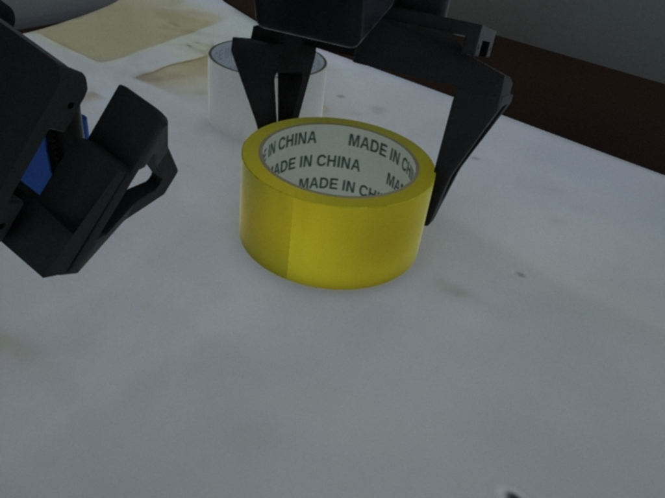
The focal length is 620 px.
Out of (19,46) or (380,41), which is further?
(380,41)

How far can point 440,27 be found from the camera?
27.1 cm

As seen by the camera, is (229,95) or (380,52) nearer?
(380,52)

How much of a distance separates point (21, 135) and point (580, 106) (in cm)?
209.0

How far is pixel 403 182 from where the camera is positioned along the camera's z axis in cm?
32.6

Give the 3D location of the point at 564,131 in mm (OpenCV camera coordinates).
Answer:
(682, -345, 1816)

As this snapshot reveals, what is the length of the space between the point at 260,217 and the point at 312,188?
3.00 inches

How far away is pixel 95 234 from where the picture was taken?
212mm

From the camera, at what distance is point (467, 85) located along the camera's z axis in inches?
10.73

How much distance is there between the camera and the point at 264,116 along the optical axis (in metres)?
0.32

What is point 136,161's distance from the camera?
207 mm

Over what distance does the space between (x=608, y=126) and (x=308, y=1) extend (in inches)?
75.31

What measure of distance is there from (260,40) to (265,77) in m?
0.03

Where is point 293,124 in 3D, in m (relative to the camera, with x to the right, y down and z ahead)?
(-0.021, -0.067, 0.330)

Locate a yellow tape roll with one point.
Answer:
(301, 192)

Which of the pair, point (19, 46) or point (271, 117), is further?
point (271, 117)

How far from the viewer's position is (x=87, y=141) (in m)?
0.21

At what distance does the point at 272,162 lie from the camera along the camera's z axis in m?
0.33
